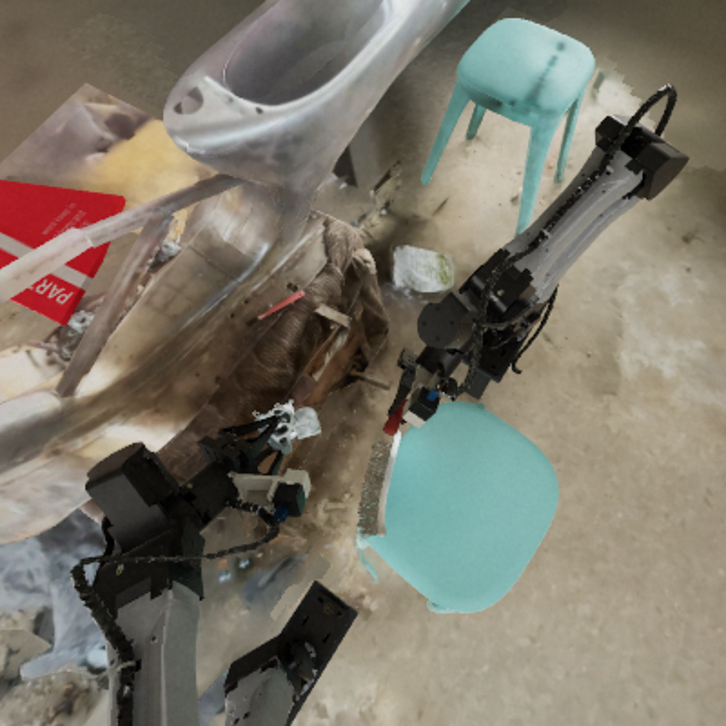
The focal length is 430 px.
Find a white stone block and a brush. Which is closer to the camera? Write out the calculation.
White stone block: pixel (427, 276), depth: about 128.8 cm
Brush: pixel (382, 478), depth: about 62.9 cm
Compare the depths: 62.9 < 128.8
Answer: brush
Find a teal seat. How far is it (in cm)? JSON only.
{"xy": [523, 80], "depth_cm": 112.5}
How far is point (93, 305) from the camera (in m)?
0.763
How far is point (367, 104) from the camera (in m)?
0.653
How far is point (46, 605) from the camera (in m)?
0.759
